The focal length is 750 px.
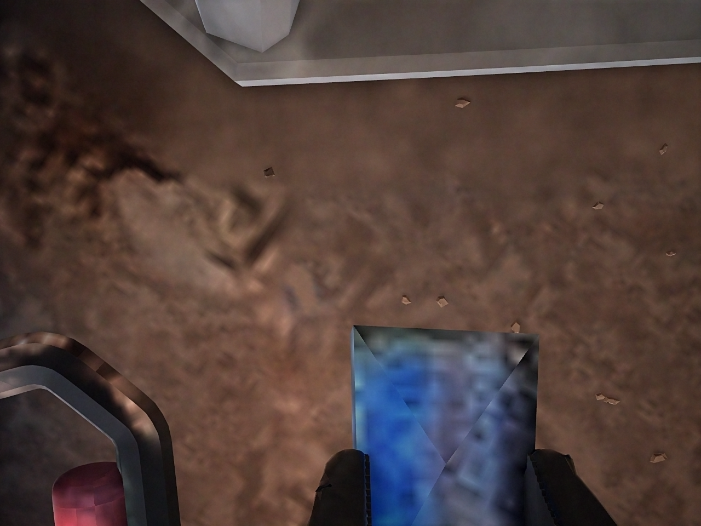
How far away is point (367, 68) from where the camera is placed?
6.94 inches

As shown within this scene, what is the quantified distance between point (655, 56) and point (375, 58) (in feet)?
0.22

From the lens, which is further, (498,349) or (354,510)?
(498,349)

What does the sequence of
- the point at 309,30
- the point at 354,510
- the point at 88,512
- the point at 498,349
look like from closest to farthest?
the point at 354,510 < the point at 498,349 < the point at 88,512 < the point at 309,30

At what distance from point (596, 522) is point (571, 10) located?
0.421 ft

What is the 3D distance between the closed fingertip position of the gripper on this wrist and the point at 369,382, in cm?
1.6

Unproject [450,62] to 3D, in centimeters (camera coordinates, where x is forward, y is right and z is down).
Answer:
(17.6, 2.4, -4.7)

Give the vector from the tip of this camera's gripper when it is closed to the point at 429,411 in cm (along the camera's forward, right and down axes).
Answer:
(0.1, -0.2, -0.9)

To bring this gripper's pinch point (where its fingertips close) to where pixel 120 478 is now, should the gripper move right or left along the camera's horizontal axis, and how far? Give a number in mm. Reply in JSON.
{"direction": "left", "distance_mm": 54}

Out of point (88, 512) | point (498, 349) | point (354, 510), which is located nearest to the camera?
point (354, 510)

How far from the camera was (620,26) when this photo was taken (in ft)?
0.57

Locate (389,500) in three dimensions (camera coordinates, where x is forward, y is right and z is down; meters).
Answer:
(0.098, 0.005, 0.031)

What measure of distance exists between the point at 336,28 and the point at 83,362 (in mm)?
93

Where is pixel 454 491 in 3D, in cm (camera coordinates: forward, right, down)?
(9.8, 1.4, 3.0)

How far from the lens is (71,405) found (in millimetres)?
134

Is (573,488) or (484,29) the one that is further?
(484,29)

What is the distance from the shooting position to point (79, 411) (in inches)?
5.29

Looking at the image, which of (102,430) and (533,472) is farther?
(102,430)

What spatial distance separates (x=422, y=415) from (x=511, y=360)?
0.58 inches

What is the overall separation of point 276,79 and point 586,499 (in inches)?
4.89

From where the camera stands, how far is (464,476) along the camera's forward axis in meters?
0.10

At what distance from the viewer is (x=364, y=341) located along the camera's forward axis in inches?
4.06

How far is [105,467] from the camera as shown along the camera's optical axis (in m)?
0.14

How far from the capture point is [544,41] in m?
0.17

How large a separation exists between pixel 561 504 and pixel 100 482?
0.278 feet

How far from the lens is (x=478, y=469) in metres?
0.10
